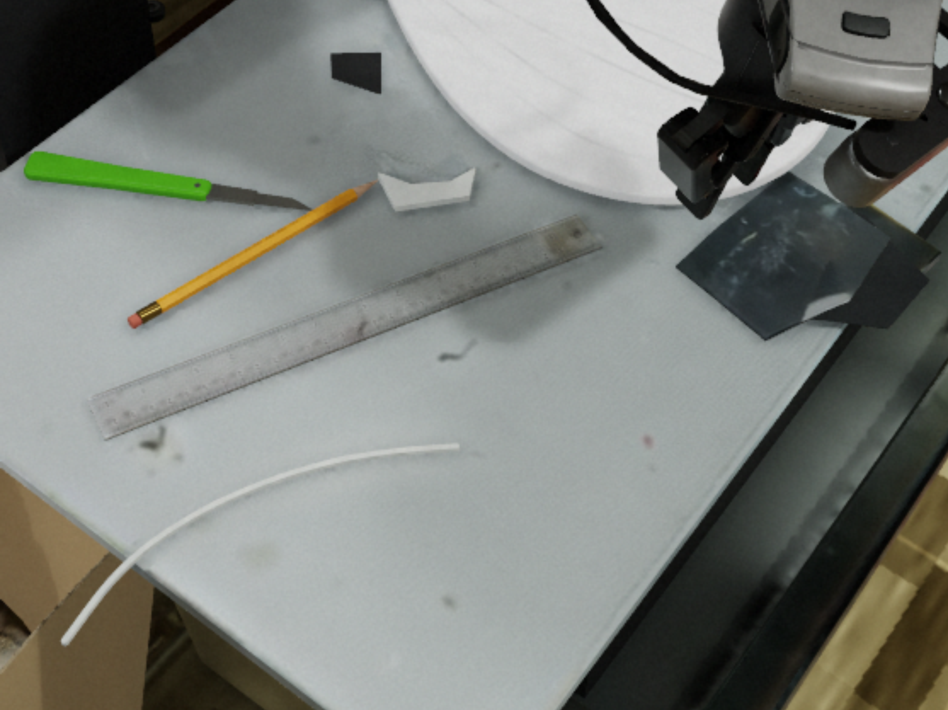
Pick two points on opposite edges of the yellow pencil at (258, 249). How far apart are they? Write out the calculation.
Physical size ~ 17.6 cm
Edges: (129, 323), (377, 181)
Apparent size = sqrt((377 - 129)**2 + (323 - 181)**2) = 286 px
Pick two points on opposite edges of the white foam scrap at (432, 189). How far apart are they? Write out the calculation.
Physical size ~ 5.3 cm
Edges: (384, 191), (471, 188)
Apparent size = sqrt((471 - 384)**2 + (191 - 188)**2) = 87 px
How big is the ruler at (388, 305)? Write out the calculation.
Physical size ~ 30.6 cm
Edges: (95, 419), (587, 229)
Apparent size = sqrt((587 - 95)**2 + (419 - 229)**2) = 527 px
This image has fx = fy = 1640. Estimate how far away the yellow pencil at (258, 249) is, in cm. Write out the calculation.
Depth = focal length * physical size / apparent size = 1640 * 17.6 / 286 = 100.9 cm
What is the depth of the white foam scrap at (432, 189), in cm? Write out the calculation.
Depth = focal length * physical size / apparent size = 1640 * 5.3 / 87 = 99.9 cm
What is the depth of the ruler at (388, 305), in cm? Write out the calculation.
Depth = focal length * physical size / apparent size = 1640 * 30.6 / 527 = 95.2 cm
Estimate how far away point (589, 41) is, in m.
1.09
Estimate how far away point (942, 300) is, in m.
1.06
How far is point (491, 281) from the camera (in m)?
0.97
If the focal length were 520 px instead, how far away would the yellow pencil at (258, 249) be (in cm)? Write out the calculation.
Depth = focal length * physical size / apparent size = 520 * 17.6 / 286 = 32.0 cm
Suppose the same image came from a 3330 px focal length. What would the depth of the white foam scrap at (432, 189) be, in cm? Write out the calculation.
Depth = focal length * physical size / apparent size = 3330 * 5.3 / 87 = 202.9 cm
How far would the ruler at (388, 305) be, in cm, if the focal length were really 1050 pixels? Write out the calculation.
Depth = focal length * physical size / apparent size = 1050 * 30.6 / 527 = 61.0 cm
